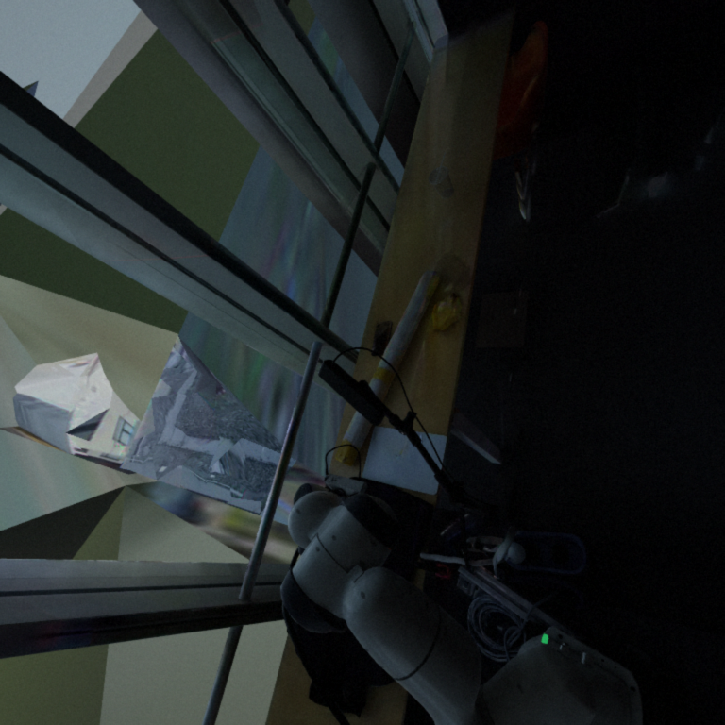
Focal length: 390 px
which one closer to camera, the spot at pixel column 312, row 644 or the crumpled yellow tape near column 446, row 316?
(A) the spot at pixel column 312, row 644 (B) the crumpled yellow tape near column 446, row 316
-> (A) the spot at pixel column 312, row 644
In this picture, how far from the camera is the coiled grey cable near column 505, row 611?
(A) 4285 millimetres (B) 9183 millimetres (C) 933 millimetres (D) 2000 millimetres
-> (C) 933 millimetres
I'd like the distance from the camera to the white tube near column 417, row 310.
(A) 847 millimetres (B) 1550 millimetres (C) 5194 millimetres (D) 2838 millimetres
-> (B) 1550 millimetres
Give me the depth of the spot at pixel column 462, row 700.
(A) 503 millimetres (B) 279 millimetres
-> (A) 503 millimetres
